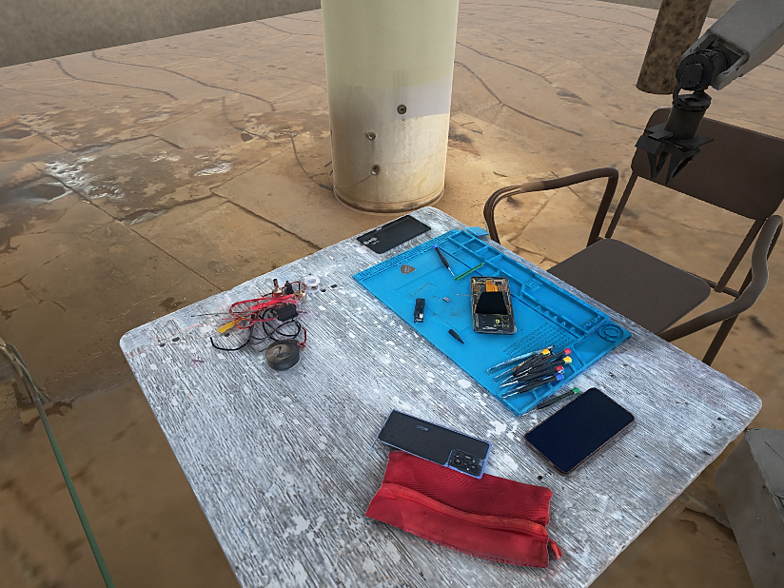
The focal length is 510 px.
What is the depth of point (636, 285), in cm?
141.1
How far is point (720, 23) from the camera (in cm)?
90.3
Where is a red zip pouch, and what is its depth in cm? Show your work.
Pixel: (406, 503)
Edges: (378, 489), (546, 531)
Apparent span = √((546 − 378)² + (531 − 489)²) = 173 px
Actual span ≈ 22.1 cm
Distance from the camera = focal length × actual span ÷ apparent span = 510 × 22.1 ÷ 173 = 65.2 cm
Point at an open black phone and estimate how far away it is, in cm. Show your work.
Pixel: (484, 284)
Edges: (472, 308), (511, 302)
Apparent span = √((511 − 472)² + (308 − 302)²) = 39 px
Actual span ≈ 8.1 cm
Distance from the camera = focal length × actual span ÷ apparent span = 510 × 8.1 ÷ 39 = 105.9 cm
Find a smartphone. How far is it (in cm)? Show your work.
Pixel: (597, 422)
Edges: (562, 408), (597, 452)
Apparent span = √((597 − 562)² + (452 − 408)²) = 56 px
Actual span ≈ 8.4 cm
Distance from the camera = focal length × actual span ÷ apparent span = 510 × 8.4 ÷ 56 = 76.5 cm
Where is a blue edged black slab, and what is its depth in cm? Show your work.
Pixel: (443, 444)
Edges: (385, 422), (486, 460)
Apparent span = √((486 − 385)² + (460 − 422)²) = 108 px
Actual span ≈ 16.1 cm
Distance from the camera = focal length × actual span ÷ apparent span = 510 × 16.1 ÷ 108 = 76.0 cm
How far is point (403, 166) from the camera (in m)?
2.431
